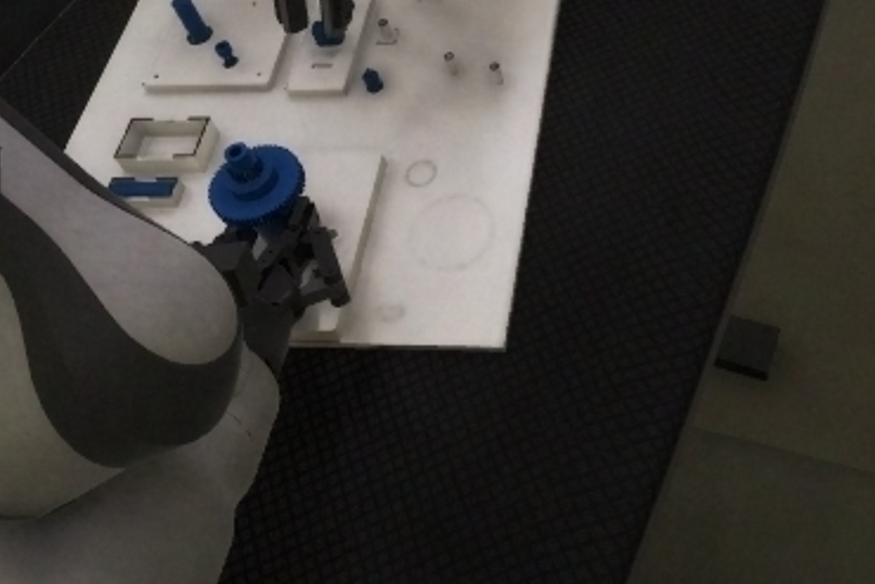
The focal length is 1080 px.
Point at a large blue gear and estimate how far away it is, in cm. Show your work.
Pixel: (230, 202)
Opposite edges: (215, 211), (300, 165)
Apparent size = sqrt((300 - 215)^2 + (211 - 165)^2) = 97 px
Real size: about 6.0 cm
Distance from the camera = focal length * real size / apparent size = 1080 * 6.0 / 97 = 66.8 cm
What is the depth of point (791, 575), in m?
1.314
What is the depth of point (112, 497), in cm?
48.4
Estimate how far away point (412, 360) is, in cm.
71.4
